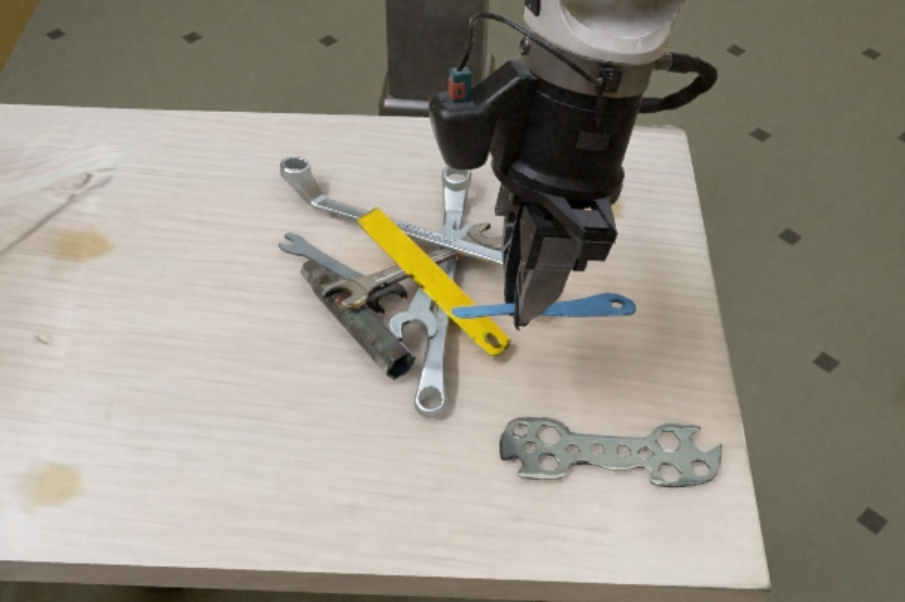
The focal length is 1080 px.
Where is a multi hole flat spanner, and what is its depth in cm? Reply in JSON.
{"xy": [564, 461], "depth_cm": 69.7}
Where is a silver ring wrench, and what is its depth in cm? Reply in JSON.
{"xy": [301, 182], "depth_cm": 85.5}
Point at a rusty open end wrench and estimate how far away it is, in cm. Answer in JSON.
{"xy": [367, 283], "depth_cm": 77.1}
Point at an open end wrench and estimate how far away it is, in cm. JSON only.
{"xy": [416, 312], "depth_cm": 76.4}
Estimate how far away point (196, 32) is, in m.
2.335
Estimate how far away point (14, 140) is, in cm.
91.6
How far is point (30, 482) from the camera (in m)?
0.683
